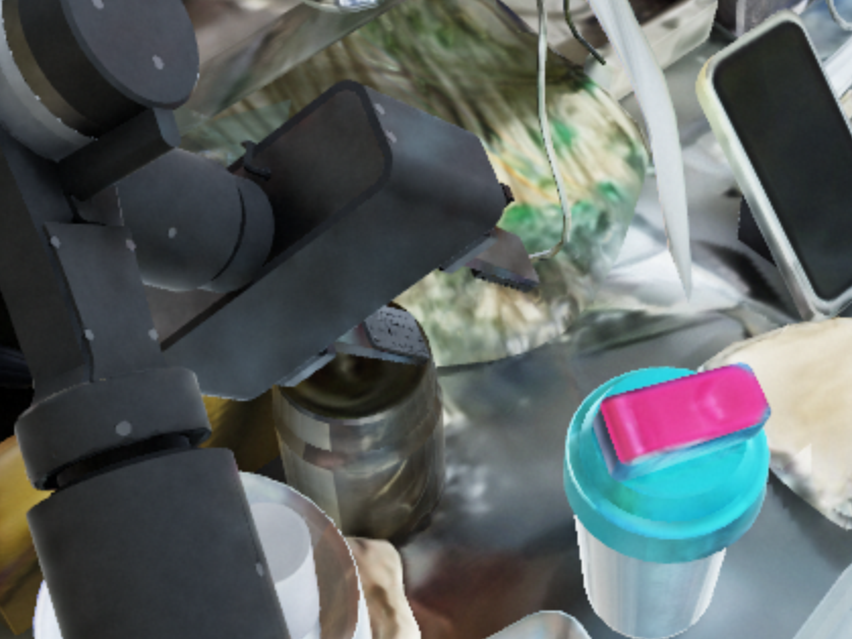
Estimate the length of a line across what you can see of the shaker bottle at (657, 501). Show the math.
Real size ≈ 8.7 cm
Endpoints: (569, 501), (762, 501)
Apparent size = 762 − 569 = 193 px
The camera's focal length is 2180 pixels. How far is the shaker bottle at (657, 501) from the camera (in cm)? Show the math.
Distance from the camera = focal length × real size ÷ apparent size = 2180 × 8.7 ÷ 193 = 98.3 cm
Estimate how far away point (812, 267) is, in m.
1.174
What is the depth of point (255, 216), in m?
0.757
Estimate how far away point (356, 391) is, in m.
1.024
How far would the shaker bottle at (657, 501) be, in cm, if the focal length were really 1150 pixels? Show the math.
Distance from the camera = focal length × real size ÷ apparent size = 1150 × 8.7 ÷ 193 = 51.8 cm
